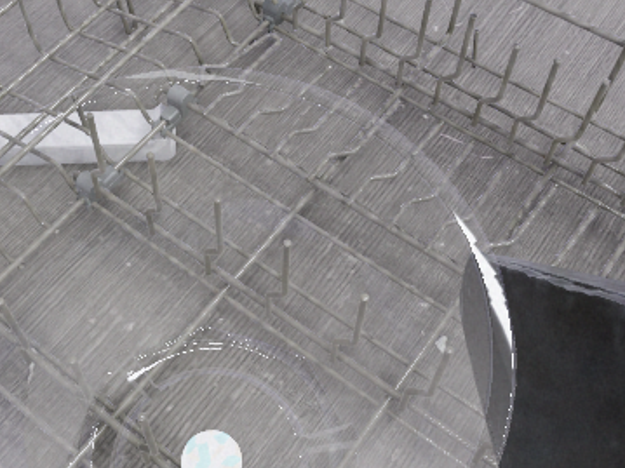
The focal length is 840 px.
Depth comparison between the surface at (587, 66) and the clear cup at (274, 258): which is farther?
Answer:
the surface at (587, 66)
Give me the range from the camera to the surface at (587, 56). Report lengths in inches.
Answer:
~24.8 in
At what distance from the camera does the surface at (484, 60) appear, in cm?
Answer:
~62.5 cm
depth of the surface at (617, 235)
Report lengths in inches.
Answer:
~21.7 in
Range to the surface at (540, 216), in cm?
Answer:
~55.6 cm
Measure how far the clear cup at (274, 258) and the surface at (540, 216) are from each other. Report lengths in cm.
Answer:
~42.2 cm
